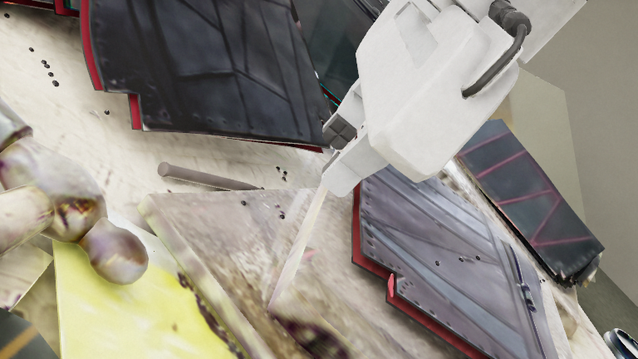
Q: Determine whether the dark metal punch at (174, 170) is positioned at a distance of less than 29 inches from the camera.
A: yes
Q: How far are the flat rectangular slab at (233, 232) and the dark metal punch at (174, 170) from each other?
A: 2.2 inches
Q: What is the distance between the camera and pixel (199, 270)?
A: 12.3 inches
